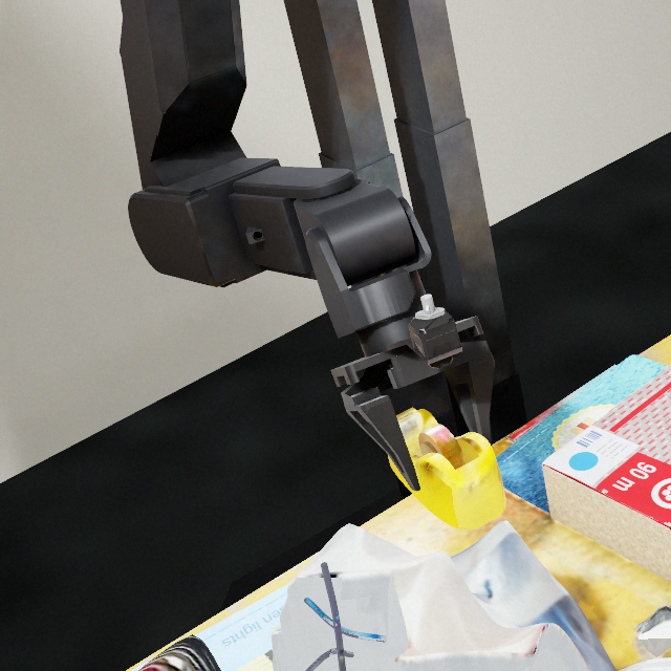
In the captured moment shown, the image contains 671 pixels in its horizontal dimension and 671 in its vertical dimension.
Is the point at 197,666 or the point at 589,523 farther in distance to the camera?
the point at 589,523

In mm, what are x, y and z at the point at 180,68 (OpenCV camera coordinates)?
(-126, -217, 1032)

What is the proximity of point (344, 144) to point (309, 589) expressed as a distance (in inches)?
23.12

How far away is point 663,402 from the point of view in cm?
99.6

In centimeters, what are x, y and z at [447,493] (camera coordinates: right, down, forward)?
(7.7, 10.9, 87.2)

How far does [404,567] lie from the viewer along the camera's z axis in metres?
0.741

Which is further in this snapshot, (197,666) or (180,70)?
(180,70)

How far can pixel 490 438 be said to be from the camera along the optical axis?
0.902m

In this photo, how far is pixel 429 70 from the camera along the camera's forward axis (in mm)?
1241

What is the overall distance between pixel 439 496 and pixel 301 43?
0.531 metres

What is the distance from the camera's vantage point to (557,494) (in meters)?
0.968

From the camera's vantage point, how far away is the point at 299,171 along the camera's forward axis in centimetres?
100.7

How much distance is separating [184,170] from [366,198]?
297mm

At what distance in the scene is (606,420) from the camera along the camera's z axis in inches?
39.07

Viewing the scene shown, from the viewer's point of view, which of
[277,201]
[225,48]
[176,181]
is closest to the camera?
[277,201]

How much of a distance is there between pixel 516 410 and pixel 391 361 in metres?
0.617

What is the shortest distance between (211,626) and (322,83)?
20.99 inches

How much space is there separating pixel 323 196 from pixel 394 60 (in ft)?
1.279

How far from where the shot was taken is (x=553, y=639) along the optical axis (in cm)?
68.8

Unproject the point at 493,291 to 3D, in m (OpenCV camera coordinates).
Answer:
(0.172, -0.048, 1.383)

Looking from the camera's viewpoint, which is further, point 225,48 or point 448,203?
point 448,203

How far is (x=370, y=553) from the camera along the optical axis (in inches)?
30.31

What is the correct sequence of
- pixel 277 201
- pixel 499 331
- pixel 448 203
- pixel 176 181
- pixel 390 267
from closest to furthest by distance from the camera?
pixel 390 267
pixel 277 201
pixel 176 181
pixel 448 203
pixel 499 331
